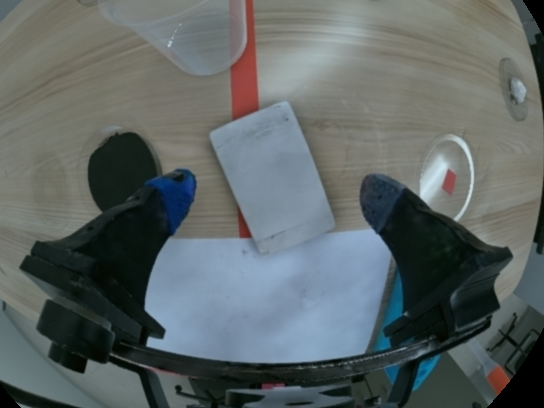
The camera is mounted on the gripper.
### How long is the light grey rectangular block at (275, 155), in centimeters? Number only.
10.1

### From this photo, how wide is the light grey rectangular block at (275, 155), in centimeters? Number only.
6.1

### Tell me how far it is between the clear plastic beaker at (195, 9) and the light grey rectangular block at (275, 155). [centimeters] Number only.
10.5

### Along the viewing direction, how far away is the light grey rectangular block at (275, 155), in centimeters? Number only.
15.3

